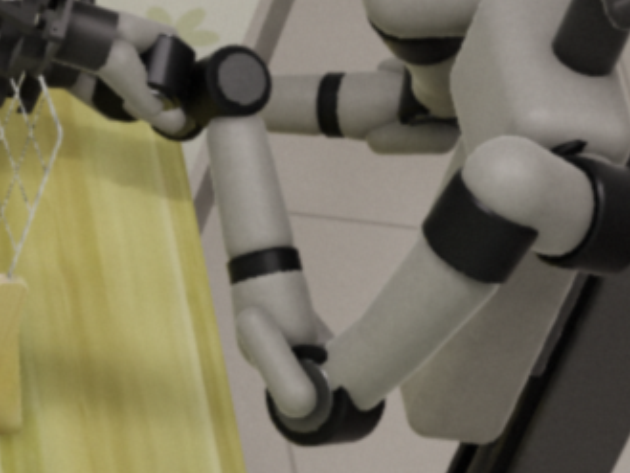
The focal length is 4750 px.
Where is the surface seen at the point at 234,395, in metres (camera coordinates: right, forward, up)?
(-0.096, 5.683, -0.190)

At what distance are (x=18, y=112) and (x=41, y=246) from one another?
5.48 inches

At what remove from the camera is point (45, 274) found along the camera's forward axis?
4614 millimetres

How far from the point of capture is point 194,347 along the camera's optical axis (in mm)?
4603

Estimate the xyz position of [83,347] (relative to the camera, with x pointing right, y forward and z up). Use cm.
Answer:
(-22.1, 455.5, -10.6)

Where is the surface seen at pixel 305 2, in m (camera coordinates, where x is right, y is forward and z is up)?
(-0.012, 6.279, 0.308)

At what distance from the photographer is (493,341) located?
4232 millimetres

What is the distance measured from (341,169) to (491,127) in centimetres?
195.3

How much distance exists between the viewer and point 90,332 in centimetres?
457.4

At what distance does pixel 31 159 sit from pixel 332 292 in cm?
119.1

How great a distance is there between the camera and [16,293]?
169.34 inches

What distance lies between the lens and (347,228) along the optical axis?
5970 millimetres

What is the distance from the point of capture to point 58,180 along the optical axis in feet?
15.486

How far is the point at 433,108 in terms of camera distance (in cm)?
447.8

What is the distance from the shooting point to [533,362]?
426.9 centimetres
